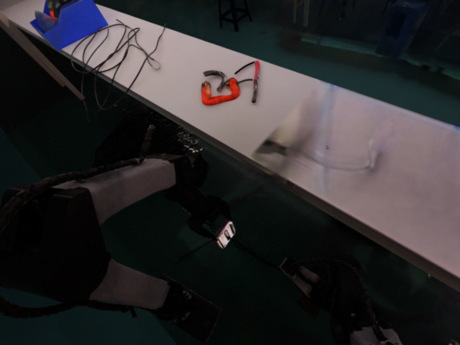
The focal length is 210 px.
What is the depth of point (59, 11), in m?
0.747
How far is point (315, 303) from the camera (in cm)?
46.6
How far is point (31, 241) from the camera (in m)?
0.243
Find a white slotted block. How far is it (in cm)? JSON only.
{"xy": [228, 223], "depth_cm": 60.7}
